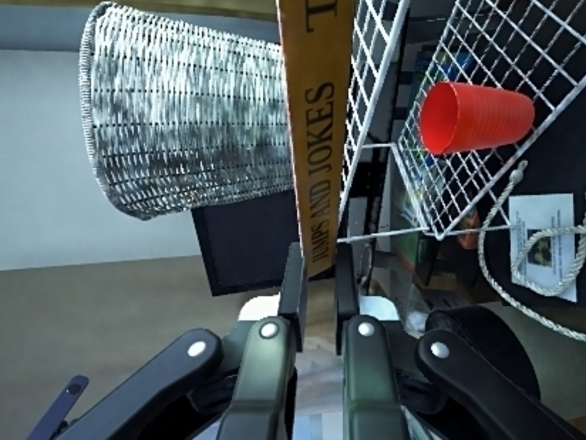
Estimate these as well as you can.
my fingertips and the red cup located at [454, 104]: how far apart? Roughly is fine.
31 cm
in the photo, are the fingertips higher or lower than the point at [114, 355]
higher
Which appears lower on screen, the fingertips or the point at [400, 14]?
the fingertips
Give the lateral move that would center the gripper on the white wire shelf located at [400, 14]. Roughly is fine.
5 cm to the right
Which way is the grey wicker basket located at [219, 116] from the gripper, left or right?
left
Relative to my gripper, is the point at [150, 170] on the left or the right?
left
